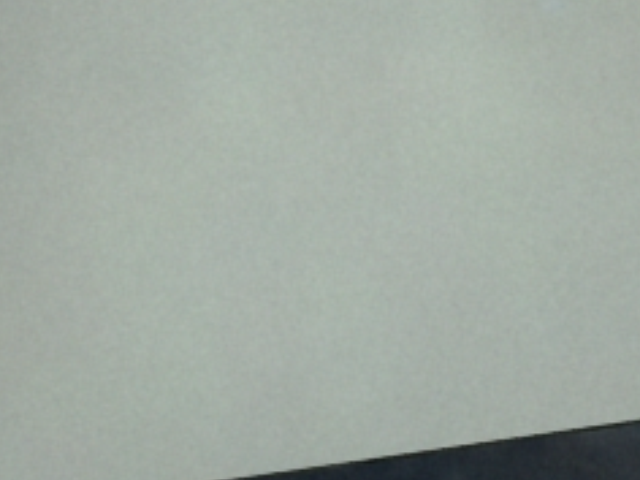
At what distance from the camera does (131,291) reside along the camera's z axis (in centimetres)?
241.0

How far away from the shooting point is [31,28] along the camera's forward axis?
7.841 feet

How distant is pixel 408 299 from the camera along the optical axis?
2.43 m

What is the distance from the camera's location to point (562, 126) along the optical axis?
7.958 feet

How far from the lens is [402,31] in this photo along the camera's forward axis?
7.911 feet

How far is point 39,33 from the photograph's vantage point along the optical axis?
239.1 centimetres

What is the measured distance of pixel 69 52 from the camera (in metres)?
2.39

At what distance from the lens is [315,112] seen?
2.41m

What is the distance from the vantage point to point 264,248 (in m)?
2.42
